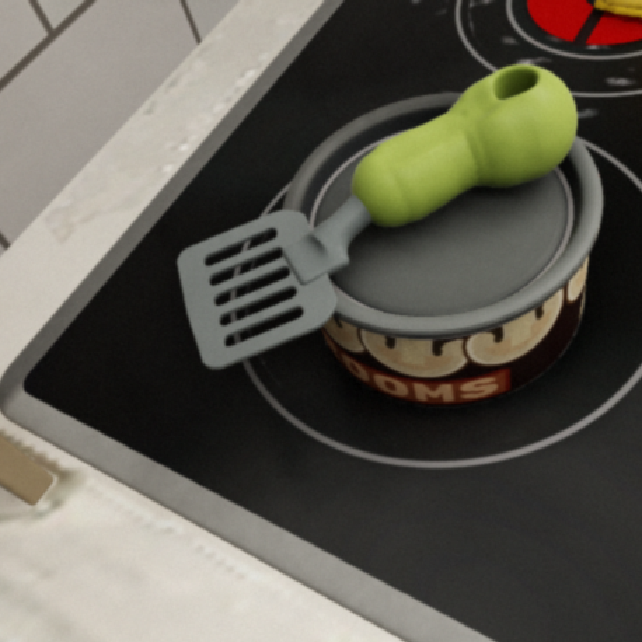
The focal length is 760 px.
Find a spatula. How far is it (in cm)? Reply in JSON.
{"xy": [485, 133], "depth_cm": 14.6}
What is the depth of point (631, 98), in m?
0.213
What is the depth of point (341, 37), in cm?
25.4
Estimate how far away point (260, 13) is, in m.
0.273
